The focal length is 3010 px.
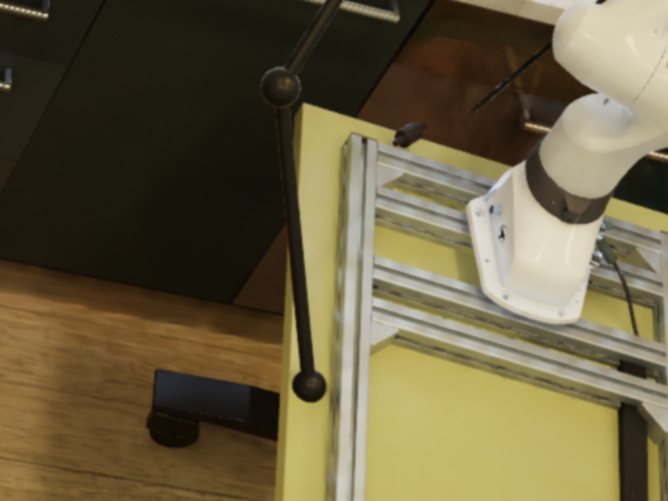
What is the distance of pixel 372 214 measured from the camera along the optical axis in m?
3.91

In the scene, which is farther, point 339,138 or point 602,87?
point 339,138

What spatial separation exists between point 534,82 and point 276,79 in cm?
80.6

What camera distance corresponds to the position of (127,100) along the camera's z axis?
13.879ft

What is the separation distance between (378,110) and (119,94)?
1.216 feet

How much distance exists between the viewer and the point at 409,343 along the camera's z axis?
3.83 meters

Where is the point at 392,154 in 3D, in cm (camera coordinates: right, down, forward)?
(7.8, -12.7, 399.4)

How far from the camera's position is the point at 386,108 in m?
4.28

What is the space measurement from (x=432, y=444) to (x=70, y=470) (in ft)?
2.88

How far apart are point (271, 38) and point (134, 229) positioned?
47.1 centimetres

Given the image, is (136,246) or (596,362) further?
(136,246)

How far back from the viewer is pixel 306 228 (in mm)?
3901

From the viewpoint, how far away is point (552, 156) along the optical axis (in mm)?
3843

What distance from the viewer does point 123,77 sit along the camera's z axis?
4190 mm

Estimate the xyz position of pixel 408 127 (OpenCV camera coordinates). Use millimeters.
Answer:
(99, -165, 4022)

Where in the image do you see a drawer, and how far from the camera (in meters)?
(6, 4), 4.011 meters

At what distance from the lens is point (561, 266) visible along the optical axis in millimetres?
3868

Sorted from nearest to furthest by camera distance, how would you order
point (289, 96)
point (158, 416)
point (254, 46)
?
point (289, 96) < point (254, 46) < point (158, 416)
